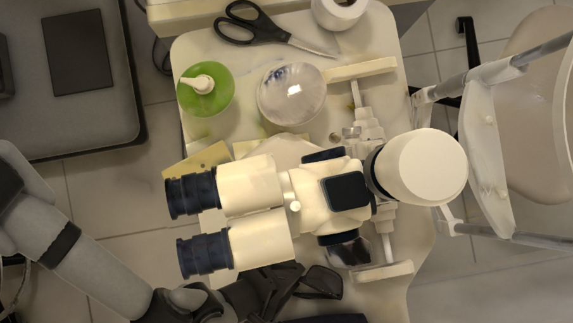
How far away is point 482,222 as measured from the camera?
78.00 inches

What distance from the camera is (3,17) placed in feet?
5.816

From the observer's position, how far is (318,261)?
44.90 inches

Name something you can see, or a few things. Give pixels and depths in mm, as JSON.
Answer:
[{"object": "white slit lamp", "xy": [357, 177], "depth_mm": 688}, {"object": "domed lid", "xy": [278, 98], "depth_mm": 1042}, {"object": "pale yellow bar", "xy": [356, 68], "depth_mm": 1104}, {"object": "black handled scissors", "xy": [265, 32], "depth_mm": 1138}, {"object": "white paper roll", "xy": [352, 12], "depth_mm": 1051}, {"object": "black sunglasses", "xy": [325, 278], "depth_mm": 1112}]

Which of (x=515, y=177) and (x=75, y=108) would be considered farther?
(x=75, y=108)

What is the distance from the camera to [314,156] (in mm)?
725

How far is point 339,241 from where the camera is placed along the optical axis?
0.722 m

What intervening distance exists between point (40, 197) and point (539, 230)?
4.913 feet

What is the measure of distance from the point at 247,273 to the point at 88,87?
0.916 meters

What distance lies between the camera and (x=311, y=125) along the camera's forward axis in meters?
1.145

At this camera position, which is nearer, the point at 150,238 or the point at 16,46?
the point at 16,46

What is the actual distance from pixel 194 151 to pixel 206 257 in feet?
1.551

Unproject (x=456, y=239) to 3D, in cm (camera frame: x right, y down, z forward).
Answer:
(46.5, 21.3, 197.8)

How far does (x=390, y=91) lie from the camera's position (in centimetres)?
115.0

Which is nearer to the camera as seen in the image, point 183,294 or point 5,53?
point 183,294

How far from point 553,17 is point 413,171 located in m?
1.156

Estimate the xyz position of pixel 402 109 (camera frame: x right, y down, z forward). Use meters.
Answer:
(0.186, -0.083, 1.150)

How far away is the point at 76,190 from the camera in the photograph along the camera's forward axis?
1953 millimetres
